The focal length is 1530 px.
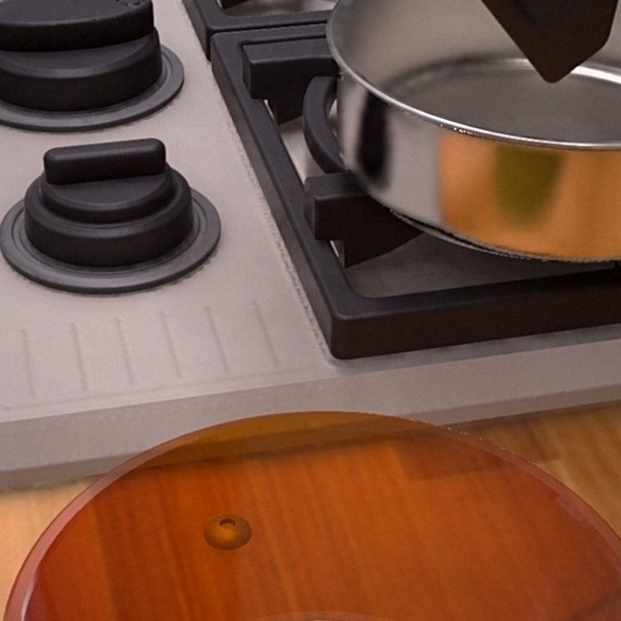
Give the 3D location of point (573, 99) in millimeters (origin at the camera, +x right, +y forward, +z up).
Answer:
(64, 370, 51)

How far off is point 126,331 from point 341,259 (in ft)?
0.173

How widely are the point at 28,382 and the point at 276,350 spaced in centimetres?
5.2

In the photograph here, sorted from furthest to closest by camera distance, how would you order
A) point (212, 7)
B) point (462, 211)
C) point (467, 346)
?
1. point (212, 7)
2. point (467, 346)
3. point (462, 211)

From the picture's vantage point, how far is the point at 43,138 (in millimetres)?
402

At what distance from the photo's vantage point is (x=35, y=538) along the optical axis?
29.4 cm

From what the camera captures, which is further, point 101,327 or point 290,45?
point 290,45

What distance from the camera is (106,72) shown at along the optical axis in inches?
15.94

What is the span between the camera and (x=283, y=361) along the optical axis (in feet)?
1.055

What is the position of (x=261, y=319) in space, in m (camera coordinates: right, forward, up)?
(-0.011, 0.334, -0.002)

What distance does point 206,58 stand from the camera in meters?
0.443

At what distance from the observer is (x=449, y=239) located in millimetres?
313

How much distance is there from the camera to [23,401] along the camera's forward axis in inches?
12.18

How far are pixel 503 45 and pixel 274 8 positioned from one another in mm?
112

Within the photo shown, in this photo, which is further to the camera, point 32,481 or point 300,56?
point 300,56

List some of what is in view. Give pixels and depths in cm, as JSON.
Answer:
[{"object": "knob", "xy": [91, 217], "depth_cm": 34.2}]

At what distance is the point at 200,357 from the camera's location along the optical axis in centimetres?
32.2
